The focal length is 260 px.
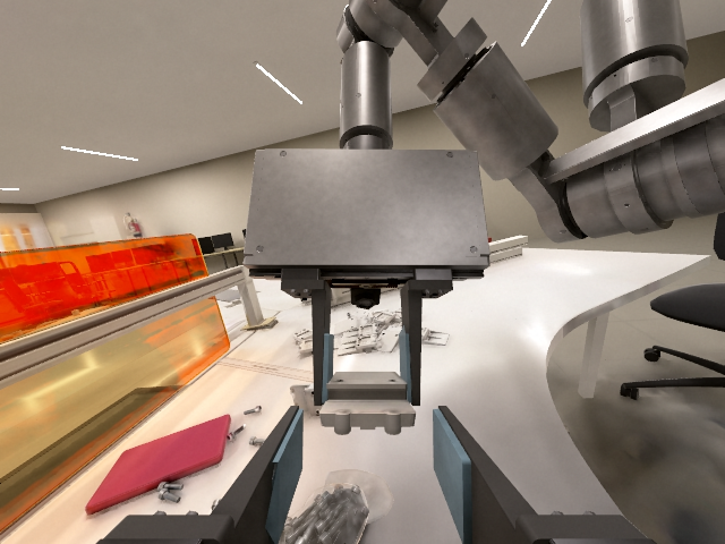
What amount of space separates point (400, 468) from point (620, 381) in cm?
162.2

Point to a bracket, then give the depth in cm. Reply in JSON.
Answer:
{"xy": [380, 393], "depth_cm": 15.0}

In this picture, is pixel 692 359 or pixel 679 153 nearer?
pixel 679 153

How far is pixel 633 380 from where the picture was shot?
4.187 ft

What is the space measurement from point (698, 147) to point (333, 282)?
0.819 feet

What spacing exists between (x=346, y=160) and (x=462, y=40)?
12.6 cm

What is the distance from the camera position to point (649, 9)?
218 millimetres

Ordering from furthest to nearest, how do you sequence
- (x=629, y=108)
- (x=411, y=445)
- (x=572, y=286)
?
(x=572, y=286) → (x=411, y=445) → (x=629, y=108)

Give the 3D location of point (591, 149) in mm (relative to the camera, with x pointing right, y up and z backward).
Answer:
(187, 100, -212)

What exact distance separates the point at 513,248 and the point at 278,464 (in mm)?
1167

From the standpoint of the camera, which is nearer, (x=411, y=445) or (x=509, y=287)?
(x=411, y=445)

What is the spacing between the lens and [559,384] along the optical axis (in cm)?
133.3

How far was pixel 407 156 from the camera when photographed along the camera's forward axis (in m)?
0.177

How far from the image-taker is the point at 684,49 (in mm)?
208

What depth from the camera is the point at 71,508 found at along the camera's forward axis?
11.81 inches

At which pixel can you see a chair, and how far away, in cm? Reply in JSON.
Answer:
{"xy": [705, 307], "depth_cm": 95.1}

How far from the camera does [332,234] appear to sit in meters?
0.163

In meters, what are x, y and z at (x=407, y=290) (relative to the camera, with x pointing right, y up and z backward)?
(0.028, -0.012, -0.164)

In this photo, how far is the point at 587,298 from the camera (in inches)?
23.27

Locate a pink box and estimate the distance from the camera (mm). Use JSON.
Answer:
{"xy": [201, 451], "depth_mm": 332}
